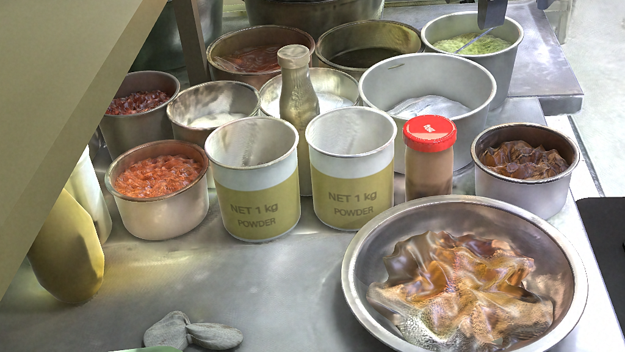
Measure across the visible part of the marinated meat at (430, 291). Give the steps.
Real size ≈ 18.4 cm
Opposite edges: (367, 291), (530, 291)
Size in pixels = 530 - 367 = 163 px
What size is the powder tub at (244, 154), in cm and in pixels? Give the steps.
Real size ≈ 16.6 cm
Opposite edges: (251, 116), (254, 241)
Size in pixels = sqrt((254 - 251)^2 + (241 - 116)^2) = 125 px
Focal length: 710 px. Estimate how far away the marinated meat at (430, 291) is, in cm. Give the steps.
Distance from the camera = focal length * real size / size in pixels = 710 * 18.4 / 163 = 80.1 cm
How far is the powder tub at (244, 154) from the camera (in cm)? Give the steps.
Distance from the camera = focal length * real size / size in pixels = 710 * 16.6 / 125 = 94.3 cm
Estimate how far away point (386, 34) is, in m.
1.229
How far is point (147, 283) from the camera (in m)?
0.888
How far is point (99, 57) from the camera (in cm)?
72.9
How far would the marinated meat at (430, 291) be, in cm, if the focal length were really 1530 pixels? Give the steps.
Distance from the camera = focal length * real size / size in pixels = 1530 * 18.4 / 163 = 172.7 cm
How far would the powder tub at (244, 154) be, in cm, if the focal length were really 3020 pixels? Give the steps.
Distance from the camera = focal length * real size / size in pixels = 3020 * 16.6 / 125 = 401.1 cm
